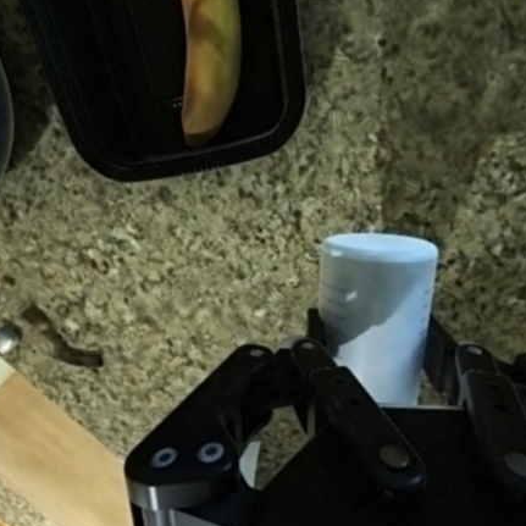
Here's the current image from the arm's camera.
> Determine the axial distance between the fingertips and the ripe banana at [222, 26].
approx. 2.3 inches
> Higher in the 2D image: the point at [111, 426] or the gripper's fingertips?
the gripper's fingertips
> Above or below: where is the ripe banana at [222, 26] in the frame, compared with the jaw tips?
above
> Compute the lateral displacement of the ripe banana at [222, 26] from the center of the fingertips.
left 3.1 inches
